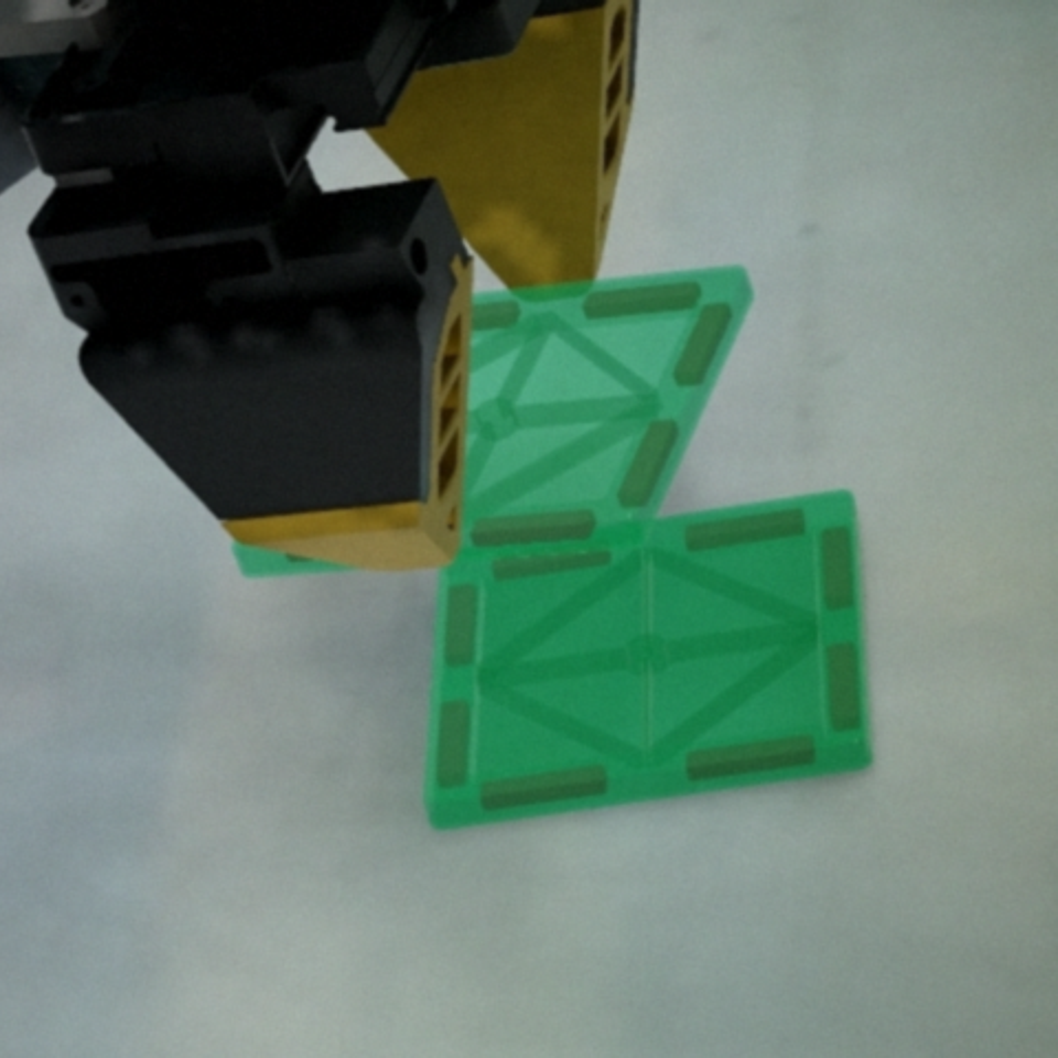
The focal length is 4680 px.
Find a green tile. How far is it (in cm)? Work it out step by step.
Position in the image: (516, 693)
Endpoints: (429, 690), (866, 627)
Size in the image = √((866 − 429)² + (690 − 627)²) = 442 px
Actual size ≈ 7.5 cm
Distance = focal length × actual size ÷ size in the image = 4680 × 7.5 ÷ 442 = 79.4 cm
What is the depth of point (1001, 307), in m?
0.875
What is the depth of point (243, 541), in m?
0.753
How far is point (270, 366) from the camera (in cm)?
72.8
